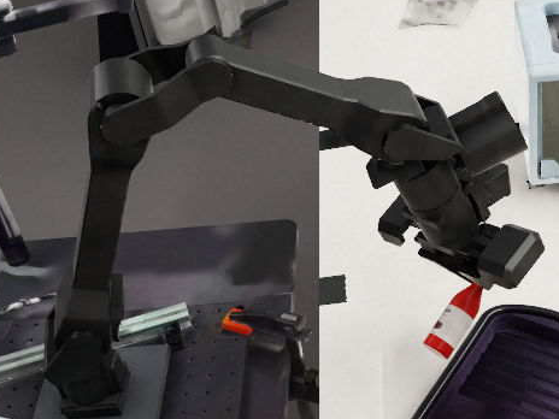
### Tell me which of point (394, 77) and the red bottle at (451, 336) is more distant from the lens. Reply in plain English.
Point (394, 77) lies farther out.

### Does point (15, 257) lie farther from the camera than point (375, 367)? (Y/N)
Y.

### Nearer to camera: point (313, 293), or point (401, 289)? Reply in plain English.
It's point (401, 289).

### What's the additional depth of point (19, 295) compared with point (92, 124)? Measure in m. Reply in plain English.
0.45 m more distance.

